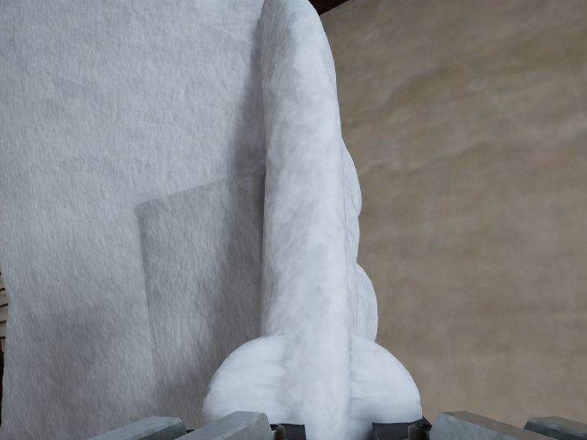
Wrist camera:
Input: Quick one: depth of the surface at (369,148)?
Output: About 44.0 centimeters
Input: Distance of the surface at (154,375) relative to the surface at (118,173)?
Output: About 9.3 centimeters
Input: Please tell me the depth of the surface at (500,196) as seen from the camera.
Output: About 36.5 centimeters
Input: Distance between the surface at (369,148) and the surface at (272,143) please
Output: About 28.6 centimeters
Input: How much distance lies between the surface at (249,282) and the surface at (500,196), point to point?
Output: About 20.9 centimeters
Input: I want to know how far the surface at (455,214) is from the camera.
Output: About 38.6 centimeters
Input: Let me know the depth of the surface at (249,282).
Output: About 21.5 centimeters
